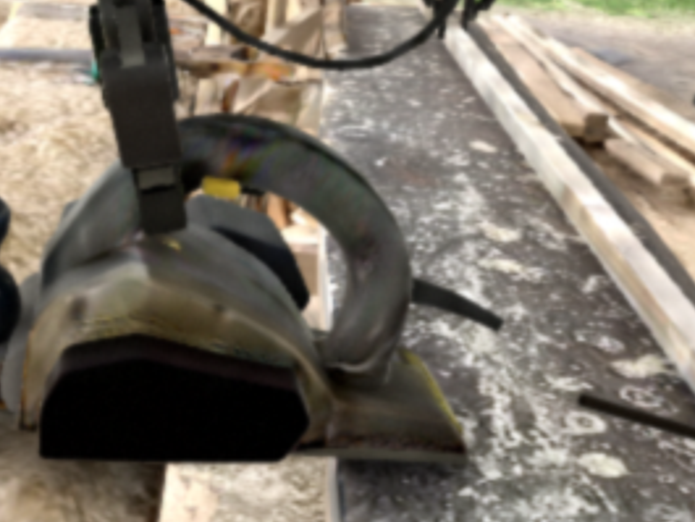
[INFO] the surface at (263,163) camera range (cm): 51.4
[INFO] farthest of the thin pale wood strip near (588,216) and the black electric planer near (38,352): thin pale wood strip
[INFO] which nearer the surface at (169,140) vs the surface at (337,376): surface at (169,140)
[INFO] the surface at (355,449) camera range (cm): 56.0
